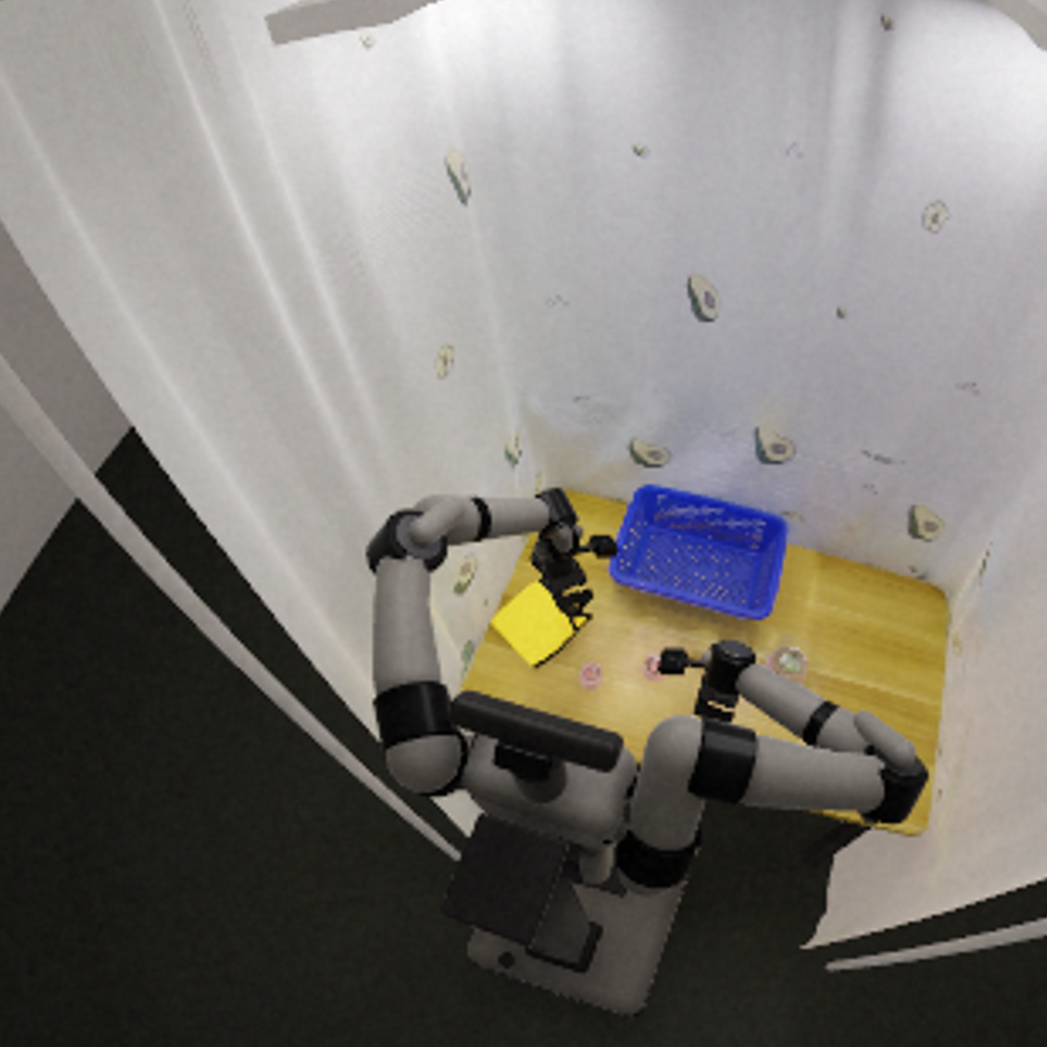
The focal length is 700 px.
Question: In the real world, how wide is the blue plastic basket at (757, 564)?
Answer: 0.34 m

Question: What's the distance to the blue plastic basket at (757, 564) from the camera position?
Answer: 1.44 m

